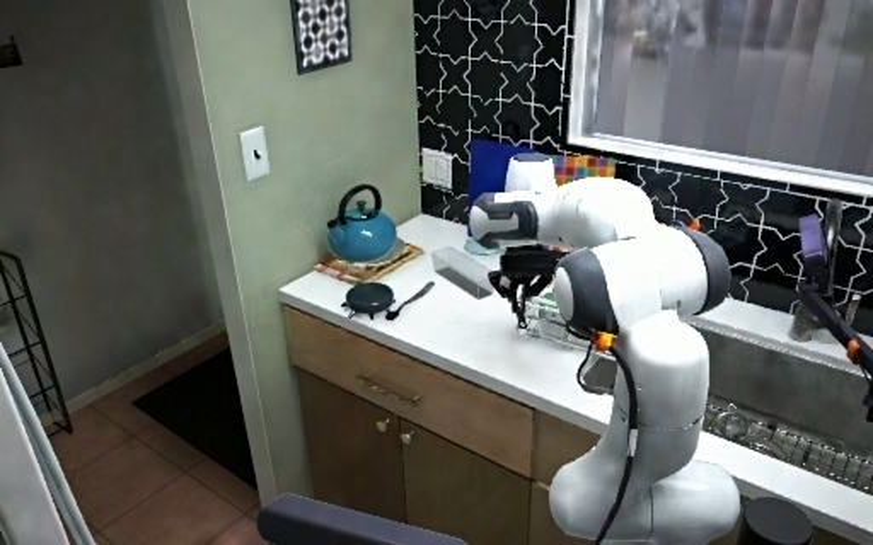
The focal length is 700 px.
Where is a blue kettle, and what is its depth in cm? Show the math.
Location: (377, 234)
Opposite edges: (342, 196), (373, 261)
Apparent span = √((373 - 342)² + (261 - 196)²) = 72 px
Actual span ≈ 20.2 cm
Depth = focal length · actual span / apparent span = 700 · 20.2 / 72 = 196.4 cm
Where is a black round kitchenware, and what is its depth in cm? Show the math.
Location: (364, 293)
Opposite edges: (346, 301), (395, 301)
Apparent span = 395 - 346 = 49 px
Actual span ≈ 12.5 cm
Depth = focal length · actual span / apparent span = 700 · 12.5 / 49 = 178.6 cm
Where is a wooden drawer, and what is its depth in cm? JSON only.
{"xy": [423, 382], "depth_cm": 171.6}
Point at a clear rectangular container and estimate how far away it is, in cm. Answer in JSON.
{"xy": [459, 276], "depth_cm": 189.2}
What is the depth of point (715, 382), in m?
1.78
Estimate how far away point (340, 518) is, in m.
0.53
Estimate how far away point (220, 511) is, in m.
2.44
